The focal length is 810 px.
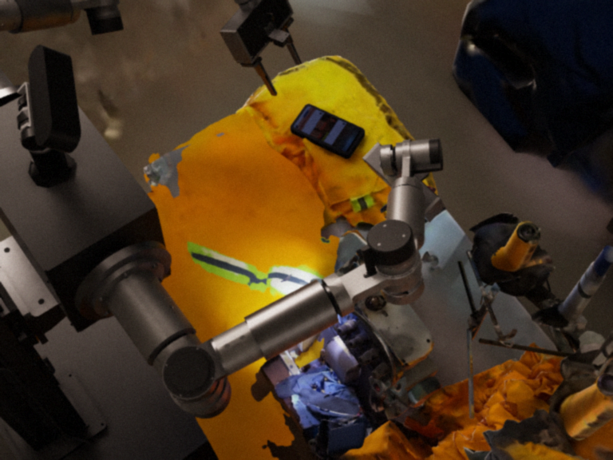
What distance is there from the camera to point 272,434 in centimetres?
152.6

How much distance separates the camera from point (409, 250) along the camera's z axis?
3.535ft

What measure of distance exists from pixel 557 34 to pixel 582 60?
0.125 meters

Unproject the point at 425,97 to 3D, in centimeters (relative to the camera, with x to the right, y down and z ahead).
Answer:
(42.0, -46.8, 284.7)

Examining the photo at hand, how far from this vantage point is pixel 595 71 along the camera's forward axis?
2.308 m

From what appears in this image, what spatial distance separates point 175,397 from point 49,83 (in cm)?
43.7

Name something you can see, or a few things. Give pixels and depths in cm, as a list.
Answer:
- light blue rag (312, 385): 158.4 cm
- yellow thread cone (512, 250): 140.2 cm
- black phone (327, 124): 180.5 cm
- thread stand (589, 354): 136.4 cm

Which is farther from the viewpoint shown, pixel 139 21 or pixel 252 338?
pixel 139 21

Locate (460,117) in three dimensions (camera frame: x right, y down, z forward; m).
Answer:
(0.534, -0.390, 2.810)

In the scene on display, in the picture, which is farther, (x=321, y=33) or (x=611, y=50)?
(x=321, y=33)

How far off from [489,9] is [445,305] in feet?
3.892

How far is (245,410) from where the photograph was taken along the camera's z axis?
1.557 metres

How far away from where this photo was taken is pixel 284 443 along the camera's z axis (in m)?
1.516

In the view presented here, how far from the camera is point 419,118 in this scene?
280.0cm

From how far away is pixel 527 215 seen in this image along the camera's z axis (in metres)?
2.635

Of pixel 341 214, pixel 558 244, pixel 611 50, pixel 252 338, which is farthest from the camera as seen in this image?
pixel 558 244

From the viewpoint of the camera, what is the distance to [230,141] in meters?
1.846

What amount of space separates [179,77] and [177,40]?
0.172 metres
